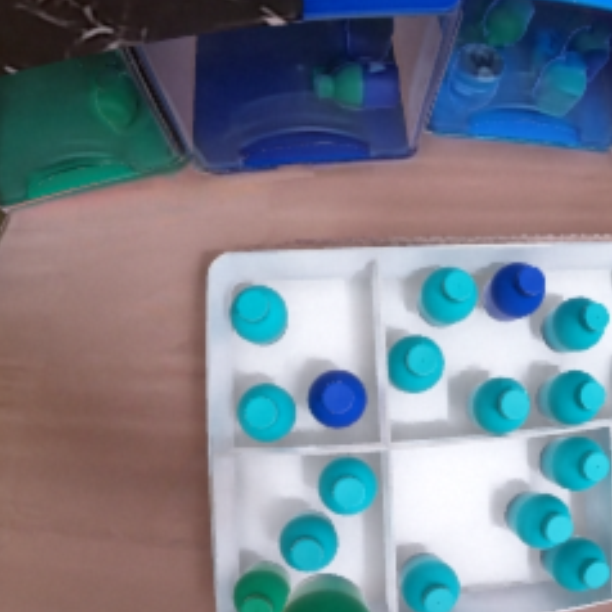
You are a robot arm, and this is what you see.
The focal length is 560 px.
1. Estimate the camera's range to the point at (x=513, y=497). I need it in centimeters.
Close to 24 centimeters.
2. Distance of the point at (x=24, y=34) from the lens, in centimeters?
Looks like 15 centimeters.
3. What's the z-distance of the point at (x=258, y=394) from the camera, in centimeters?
Close to 23 centimeters.
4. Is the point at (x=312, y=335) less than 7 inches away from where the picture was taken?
No.
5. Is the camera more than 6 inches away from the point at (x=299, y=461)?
Yes.
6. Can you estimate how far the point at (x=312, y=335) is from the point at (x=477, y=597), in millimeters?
About 149 millimeters.
